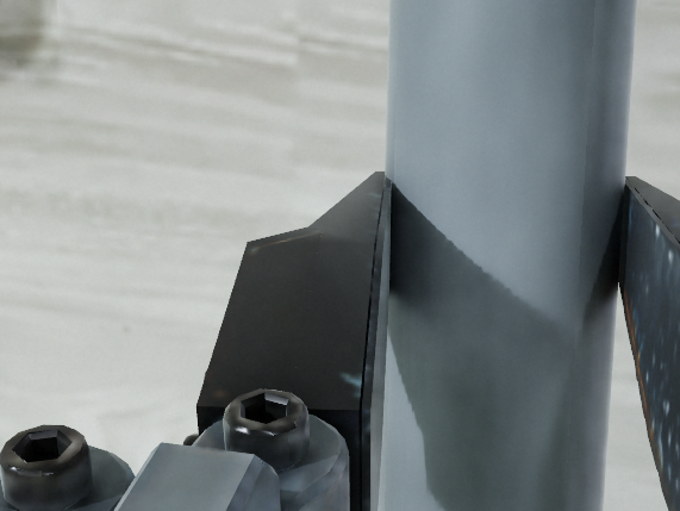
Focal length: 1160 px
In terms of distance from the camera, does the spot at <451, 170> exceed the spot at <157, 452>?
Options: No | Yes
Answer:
Yes
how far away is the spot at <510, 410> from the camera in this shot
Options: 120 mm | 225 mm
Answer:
120 mm
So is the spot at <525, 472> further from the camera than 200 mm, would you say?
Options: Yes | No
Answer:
No
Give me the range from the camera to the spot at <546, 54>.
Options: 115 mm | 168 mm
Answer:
115 mm
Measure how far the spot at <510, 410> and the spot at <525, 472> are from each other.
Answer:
7 mm
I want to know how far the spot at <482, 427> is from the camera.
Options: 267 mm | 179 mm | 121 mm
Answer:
121 mm
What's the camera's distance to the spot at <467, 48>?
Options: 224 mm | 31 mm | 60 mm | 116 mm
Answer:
116 mm
